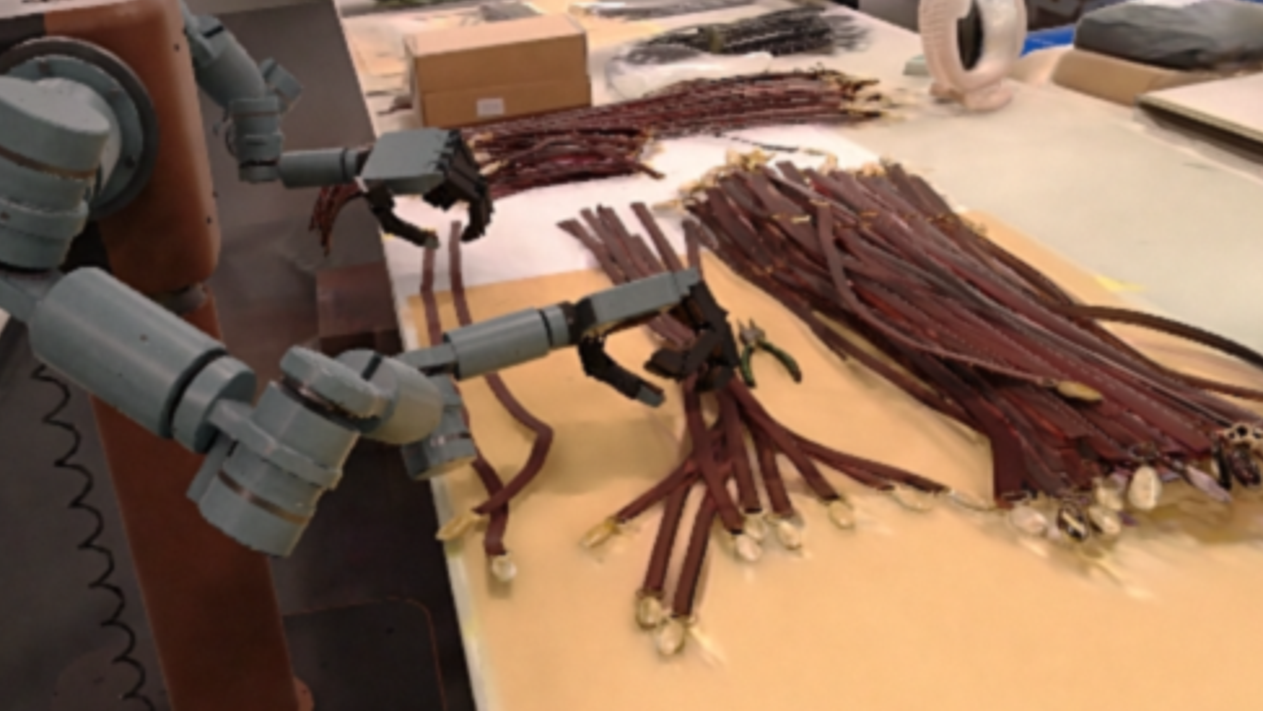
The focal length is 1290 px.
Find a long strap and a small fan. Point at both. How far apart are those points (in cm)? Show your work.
Long strap: pixel (717, 491), depth ≈ 113.3 cm
Small fan: pixel (989, 29), depth ≈ 214.8 cm
Offset across the image ≈ 94.1 cm
Depth offset = 214.8 − 113.3 = 101.5 cm
Total distance = √(offset across the image² + depth offset²) = √(94.1² + 101.5²) = 138.4 cm
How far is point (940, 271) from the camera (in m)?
1.429
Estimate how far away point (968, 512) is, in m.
1.071
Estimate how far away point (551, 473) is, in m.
1.214
